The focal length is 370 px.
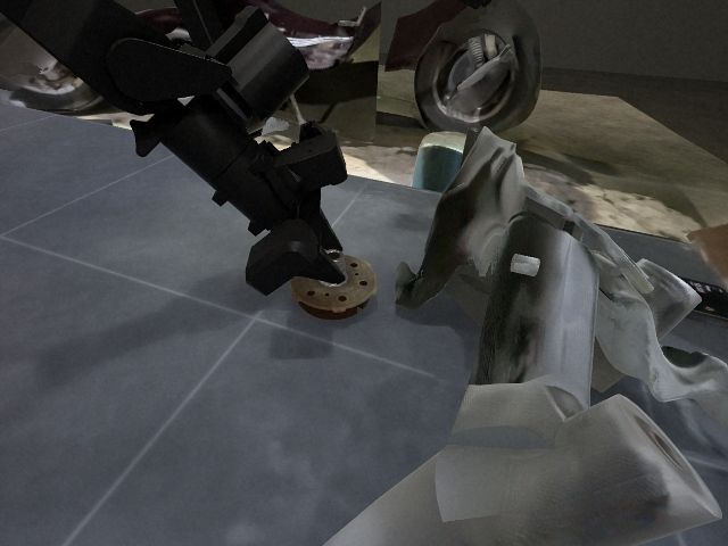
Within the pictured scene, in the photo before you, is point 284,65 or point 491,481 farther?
point 284,65

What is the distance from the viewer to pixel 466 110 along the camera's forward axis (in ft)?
4.112

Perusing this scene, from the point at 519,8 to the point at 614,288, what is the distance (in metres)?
1.044

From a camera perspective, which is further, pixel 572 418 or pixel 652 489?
pixel 572 418

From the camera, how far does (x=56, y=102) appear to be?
4.075 feet

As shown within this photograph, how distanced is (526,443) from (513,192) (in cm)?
20.2

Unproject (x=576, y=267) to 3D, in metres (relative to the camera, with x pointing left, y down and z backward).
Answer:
(-0.144, -0.003, -0.247)

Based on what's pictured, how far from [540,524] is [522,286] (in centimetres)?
15.2

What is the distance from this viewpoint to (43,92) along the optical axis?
122.6 centimetres

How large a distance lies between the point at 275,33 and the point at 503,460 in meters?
0.326

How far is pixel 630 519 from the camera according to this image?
133 mm

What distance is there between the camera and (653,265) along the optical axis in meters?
0.302

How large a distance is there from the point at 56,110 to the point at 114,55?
1462 millimetres

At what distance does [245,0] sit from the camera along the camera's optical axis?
4.024ft

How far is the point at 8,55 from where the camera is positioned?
1.264m

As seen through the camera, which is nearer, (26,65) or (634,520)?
(634,520)

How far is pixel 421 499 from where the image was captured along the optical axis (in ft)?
0.583

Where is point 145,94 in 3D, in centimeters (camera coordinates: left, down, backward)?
(14.3, -11.6, -23.8)

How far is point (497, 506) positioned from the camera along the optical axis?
156 mm

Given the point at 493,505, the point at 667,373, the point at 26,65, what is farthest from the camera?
the point at 26,65

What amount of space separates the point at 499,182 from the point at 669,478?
0.784 ft

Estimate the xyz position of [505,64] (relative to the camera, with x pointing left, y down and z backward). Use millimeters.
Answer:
(-424, -626, -1094)

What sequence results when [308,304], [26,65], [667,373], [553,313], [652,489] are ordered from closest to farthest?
[652,489] < [553,313] < [667,373] < [308,304] < [26,65]
